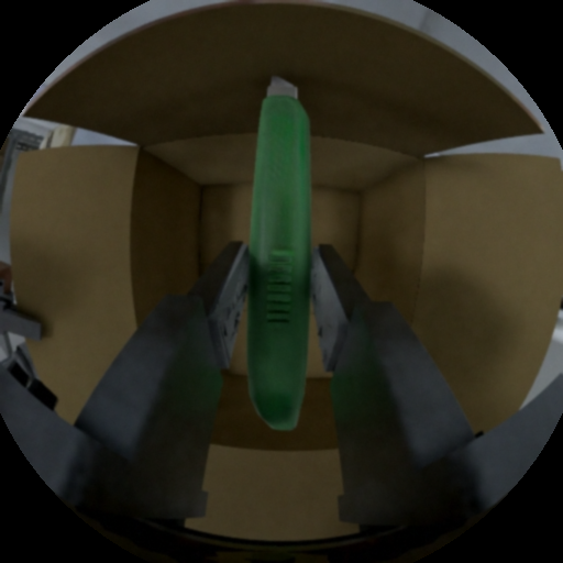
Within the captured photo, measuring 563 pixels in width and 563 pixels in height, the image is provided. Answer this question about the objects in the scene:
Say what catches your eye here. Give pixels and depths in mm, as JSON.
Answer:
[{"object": "green cutter", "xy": [282, 220], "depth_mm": 62}]

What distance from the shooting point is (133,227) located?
0.457 ft

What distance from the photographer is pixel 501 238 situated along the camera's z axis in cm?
8.3

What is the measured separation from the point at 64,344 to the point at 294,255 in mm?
198

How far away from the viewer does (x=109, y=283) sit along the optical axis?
13.1cm

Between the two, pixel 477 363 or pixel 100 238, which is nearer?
pixel 477 363

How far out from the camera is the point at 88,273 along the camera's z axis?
0.386 ft

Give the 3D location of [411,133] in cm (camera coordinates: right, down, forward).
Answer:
(7.7, -8.8, 8.9)

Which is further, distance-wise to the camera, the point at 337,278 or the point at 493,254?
the point at 493,254

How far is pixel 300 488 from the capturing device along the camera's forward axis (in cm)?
14.9

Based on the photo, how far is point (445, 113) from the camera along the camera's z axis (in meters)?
0.054

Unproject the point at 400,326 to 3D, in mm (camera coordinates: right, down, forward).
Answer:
(18, 7, 28)

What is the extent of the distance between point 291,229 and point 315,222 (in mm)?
233

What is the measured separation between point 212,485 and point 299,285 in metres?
0.243

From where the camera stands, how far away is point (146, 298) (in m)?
0.166

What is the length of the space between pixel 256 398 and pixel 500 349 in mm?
157

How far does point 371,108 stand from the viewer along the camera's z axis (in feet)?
0.240

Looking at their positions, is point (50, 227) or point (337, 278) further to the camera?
point (50, 227)
